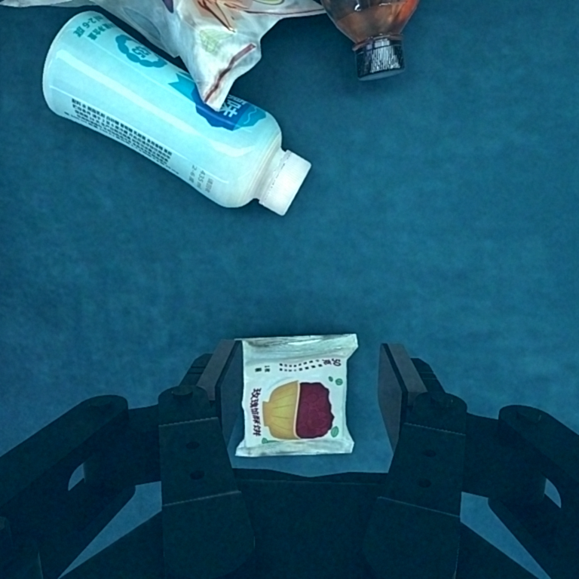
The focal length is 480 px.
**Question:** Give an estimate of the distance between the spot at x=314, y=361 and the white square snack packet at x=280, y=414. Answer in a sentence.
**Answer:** The distance separating the spot at x=314, y=361 and the white square snack packet at x=280, y=414 is roughly 5.3 centimeters.

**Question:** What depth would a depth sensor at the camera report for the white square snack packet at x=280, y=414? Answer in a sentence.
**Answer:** The depth of the white square snack packet at x=280, y=414 is 38.2 centimeters.

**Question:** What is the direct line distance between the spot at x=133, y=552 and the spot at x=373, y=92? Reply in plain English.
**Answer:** Straight-line distance, the spot at x=133, y=552 to the spot at x=373, y=92: 33.3 centimeters.

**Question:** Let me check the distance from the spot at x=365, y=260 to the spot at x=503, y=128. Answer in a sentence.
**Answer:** The real-world distance between the spot at x=365, y=260 and the spot at x=503, y=128 is approximately 13.4 centimeters.

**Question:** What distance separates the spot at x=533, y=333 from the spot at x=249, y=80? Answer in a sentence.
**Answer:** A string stretched from the spot at x=533, y=333 to the spot at x=249, y=80 would measure 28.9 centimeters.

